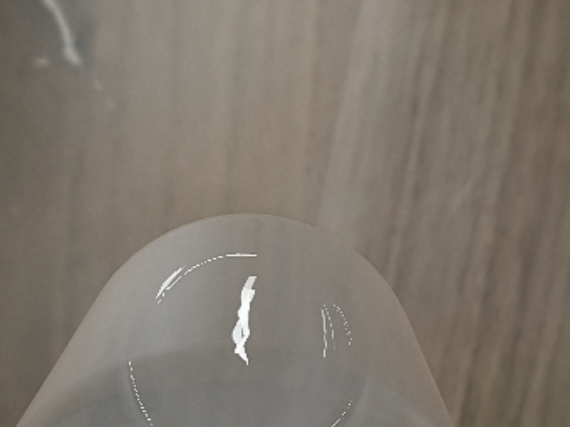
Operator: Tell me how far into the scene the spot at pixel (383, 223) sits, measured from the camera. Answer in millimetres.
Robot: 204 mm
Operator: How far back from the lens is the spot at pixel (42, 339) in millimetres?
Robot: 208 mm
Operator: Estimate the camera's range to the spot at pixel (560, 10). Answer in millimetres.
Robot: 197 mm
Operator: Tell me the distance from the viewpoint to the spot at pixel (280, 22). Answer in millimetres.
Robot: 197 mm
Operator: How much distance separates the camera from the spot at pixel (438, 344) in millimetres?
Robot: 209 mm
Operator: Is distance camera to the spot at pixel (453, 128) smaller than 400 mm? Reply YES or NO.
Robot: YES
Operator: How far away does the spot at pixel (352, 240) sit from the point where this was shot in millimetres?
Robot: 205 mm
